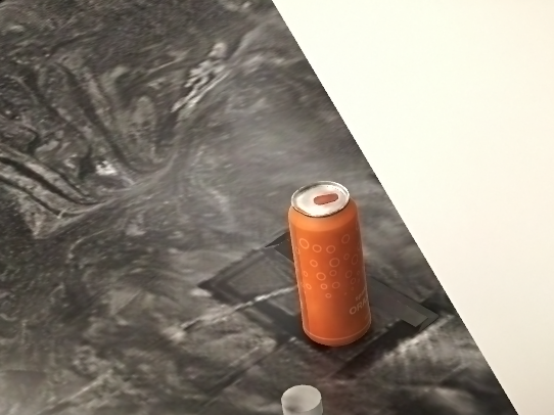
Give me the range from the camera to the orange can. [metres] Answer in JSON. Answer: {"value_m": 1.6}
